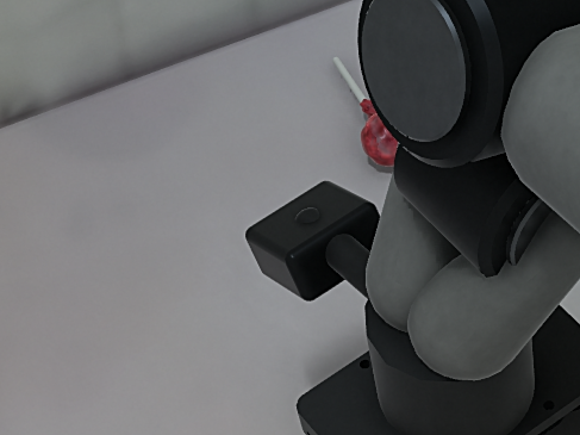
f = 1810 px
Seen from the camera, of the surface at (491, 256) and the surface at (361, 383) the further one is the surface at (361, 383).
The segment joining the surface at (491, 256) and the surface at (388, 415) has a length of 4 inches.
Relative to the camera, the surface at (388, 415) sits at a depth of 25 inches.
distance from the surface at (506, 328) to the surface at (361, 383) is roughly 4 inches
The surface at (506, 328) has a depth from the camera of 23 inches.
